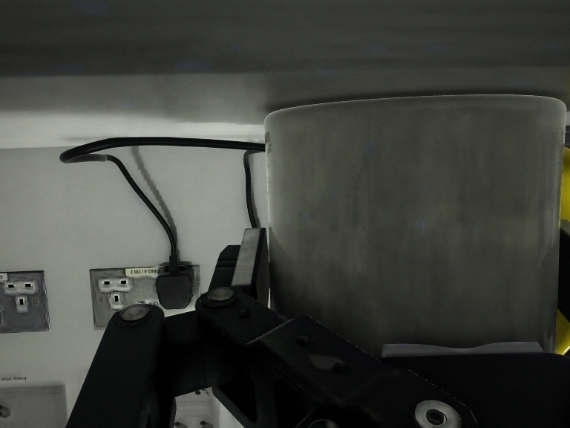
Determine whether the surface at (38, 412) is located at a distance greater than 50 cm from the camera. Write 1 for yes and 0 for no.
1
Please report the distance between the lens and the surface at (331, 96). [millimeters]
Depth: 100 mm.
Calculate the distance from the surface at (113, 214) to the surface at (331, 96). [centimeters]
Roughly 59 cm.
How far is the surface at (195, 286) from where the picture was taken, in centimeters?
Somewhere near 65 cm.
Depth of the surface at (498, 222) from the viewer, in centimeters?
I'd estimate 10 cm.
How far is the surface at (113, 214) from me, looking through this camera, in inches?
Around 25 in.
